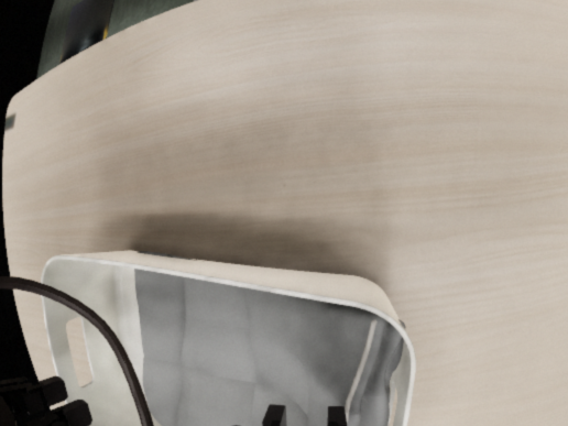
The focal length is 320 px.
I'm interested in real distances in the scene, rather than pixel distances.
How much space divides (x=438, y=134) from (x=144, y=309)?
0.955 ft

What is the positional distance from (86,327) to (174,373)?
94mm

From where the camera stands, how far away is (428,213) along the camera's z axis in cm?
21.9

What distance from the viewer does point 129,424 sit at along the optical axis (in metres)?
0.25

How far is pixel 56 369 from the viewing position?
0.664ft

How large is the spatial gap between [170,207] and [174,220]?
0.01m

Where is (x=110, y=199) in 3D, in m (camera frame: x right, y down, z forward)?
(-0.178, -0.014, 0.290)

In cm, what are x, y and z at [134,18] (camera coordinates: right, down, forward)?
(-63.6, -78.4, 102.5)

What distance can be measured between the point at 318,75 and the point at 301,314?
181 mm

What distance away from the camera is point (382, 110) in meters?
0.23

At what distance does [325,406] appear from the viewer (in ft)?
0.53

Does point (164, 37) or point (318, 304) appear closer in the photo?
point (318, 304)

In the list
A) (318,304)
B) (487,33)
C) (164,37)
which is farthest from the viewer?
(164,37)

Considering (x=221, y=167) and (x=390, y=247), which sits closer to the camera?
(x=390, y=247)

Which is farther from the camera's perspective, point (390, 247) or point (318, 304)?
point (390, 247)

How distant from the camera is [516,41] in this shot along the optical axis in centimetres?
19.2

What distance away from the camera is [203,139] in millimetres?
262

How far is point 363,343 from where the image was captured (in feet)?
0.46

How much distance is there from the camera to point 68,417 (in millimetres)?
136

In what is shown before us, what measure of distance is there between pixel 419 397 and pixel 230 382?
0.16 meters

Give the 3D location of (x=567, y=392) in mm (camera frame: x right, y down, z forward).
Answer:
(275, 182, 183)

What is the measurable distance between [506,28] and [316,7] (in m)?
0.17

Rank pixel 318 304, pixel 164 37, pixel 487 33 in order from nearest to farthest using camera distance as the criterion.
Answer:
1. pixel 318 304
2. pixel 487 33
3. pixel 164 37
